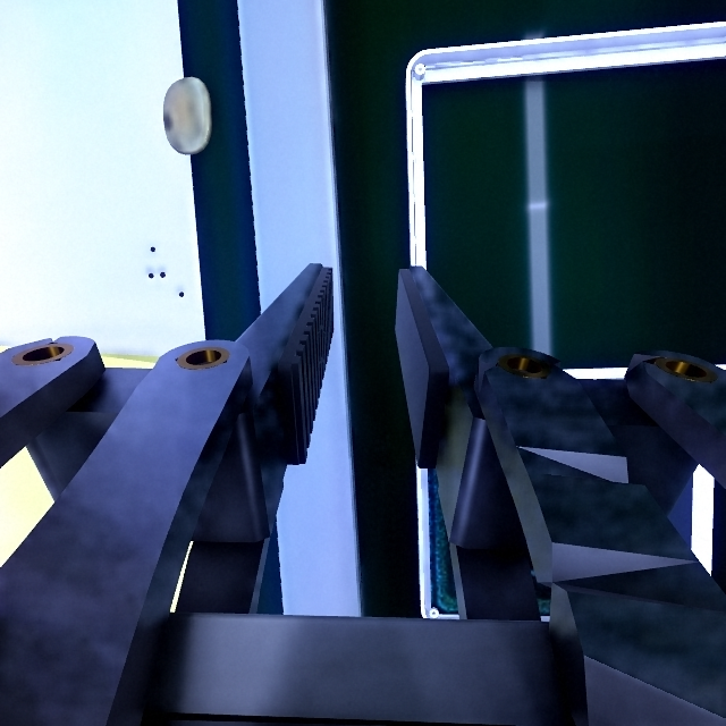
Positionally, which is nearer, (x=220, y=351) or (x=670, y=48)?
(x=220, y=351)

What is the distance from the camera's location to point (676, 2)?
6.46 inches

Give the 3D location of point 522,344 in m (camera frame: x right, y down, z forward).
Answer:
(0.077, -0.009, 0.179)

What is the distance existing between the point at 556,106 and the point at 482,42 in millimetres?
45

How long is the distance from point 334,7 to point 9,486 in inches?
10.81

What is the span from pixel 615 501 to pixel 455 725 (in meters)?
0.017

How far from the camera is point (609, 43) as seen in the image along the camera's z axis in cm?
16.1

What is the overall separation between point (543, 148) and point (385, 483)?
0.584 ft

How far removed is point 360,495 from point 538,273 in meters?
0.140

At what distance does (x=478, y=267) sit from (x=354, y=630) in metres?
0.176

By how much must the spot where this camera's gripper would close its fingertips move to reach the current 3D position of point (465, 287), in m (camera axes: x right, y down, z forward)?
(0.049, -0.018, 0.066)

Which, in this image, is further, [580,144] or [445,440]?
[580,144]

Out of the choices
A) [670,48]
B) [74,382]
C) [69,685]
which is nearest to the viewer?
[69,685]

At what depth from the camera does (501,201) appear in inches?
6.90

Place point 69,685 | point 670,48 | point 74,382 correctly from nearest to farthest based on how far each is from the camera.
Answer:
point 69,685 < point 74,382 < point 670,48

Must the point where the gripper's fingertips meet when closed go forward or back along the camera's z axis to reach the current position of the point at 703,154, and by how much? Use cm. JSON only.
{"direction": "forward", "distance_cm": 5.4}

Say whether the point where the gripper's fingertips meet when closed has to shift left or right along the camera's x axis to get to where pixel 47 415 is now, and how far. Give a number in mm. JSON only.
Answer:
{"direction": "left", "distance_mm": 34}

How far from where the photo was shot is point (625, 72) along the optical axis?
167 mm

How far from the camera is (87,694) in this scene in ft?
0.053

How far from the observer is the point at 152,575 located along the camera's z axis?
21 mm

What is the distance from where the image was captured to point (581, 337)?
0.177 metres

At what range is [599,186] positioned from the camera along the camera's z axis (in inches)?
6.76

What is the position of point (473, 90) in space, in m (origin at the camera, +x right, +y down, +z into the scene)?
(0.052, -0.127, 0.173)

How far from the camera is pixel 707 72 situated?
165 mm

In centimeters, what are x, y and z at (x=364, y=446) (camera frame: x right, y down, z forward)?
(0.1, 4.2, 18.8)

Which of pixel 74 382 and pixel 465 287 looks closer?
pixel 74 382

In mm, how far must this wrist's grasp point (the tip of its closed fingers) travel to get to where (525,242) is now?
106
